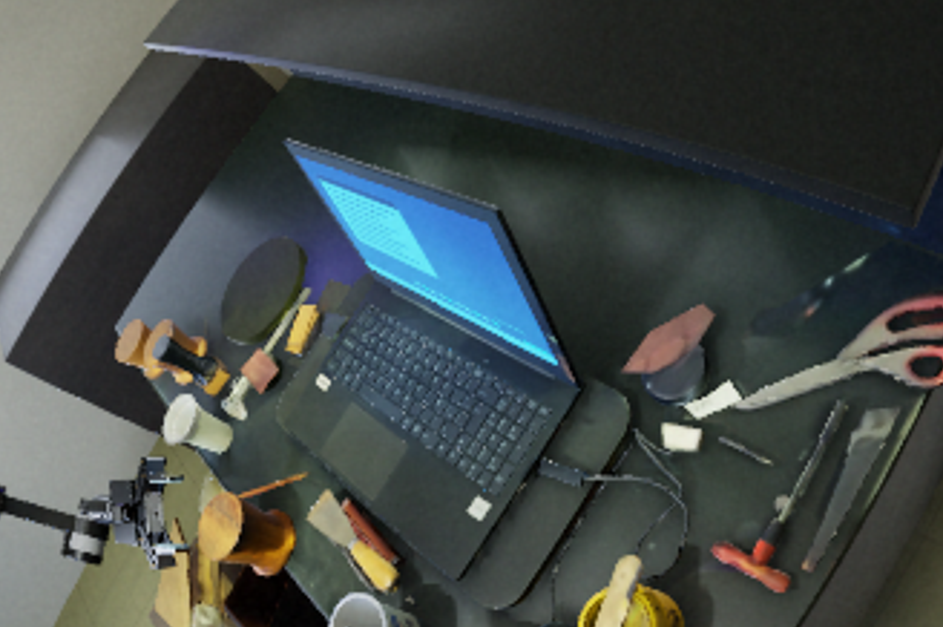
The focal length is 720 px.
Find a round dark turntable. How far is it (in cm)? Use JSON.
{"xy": [263, 309], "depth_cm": 110.2}
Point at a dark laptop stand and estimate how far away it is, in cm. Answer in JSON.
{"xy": [507, 562], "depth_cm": 69.3}
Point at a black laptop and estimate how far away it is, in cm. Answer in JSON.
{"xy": [432, 326], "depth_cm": 86.6}
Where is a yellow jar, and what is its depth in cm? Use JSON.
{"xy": [659, 619], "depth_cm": 55.4}
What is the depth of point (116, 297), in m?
1.521
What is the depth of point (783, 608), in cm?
55.6
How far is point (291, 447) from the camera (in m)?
0.956
